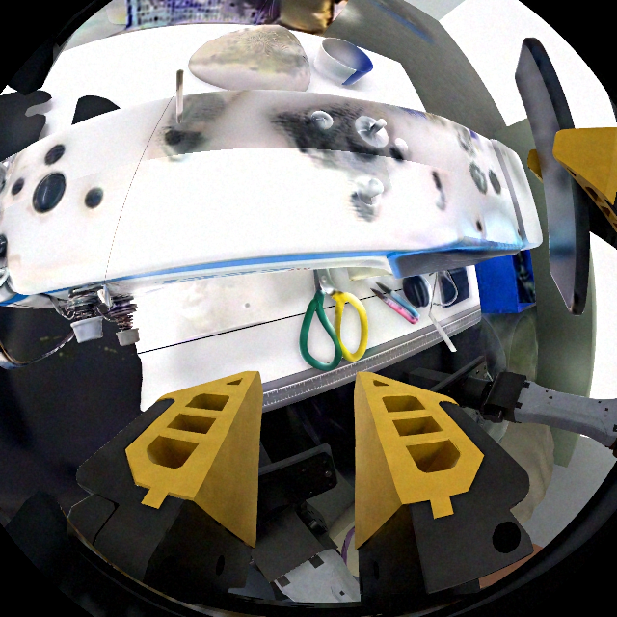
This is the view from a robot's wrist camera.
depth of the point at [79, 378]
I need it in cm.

22

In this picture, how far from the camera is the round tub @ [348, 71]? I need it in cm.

34

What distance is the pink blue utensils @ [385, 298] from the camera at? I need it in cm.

39

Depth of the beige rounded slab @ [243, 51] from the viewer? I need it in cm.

27

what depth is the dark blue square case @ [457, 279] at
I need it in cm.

46

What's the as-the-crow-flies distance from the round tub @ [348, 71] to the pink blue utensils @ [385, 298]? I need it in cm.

44

